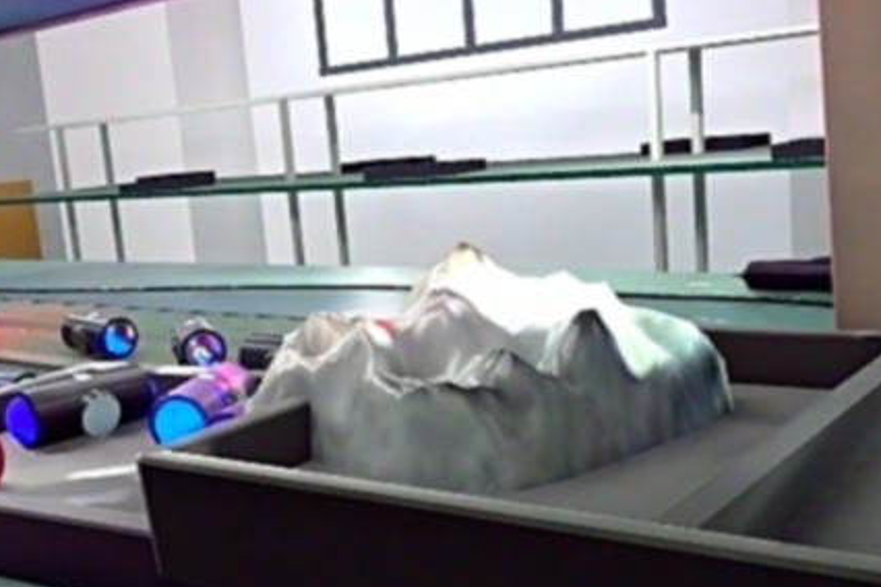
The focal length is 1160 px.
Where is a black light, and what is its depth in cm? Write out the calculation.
Position in the image: (42, 408)
Edges: (6, 423), (154, 390)
Size in the image = √((154 - 6)² + (423 - 390)²) = 152 px
Actual size ≈ 11.1 cm
Distance = focal length × actual size / size in the image = 1160 × 11.1 / 152 = 84.7 cm
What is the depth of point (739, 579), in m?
0.304
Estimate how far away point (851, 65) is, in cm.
55.2
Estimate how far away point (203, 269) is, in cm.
202.3
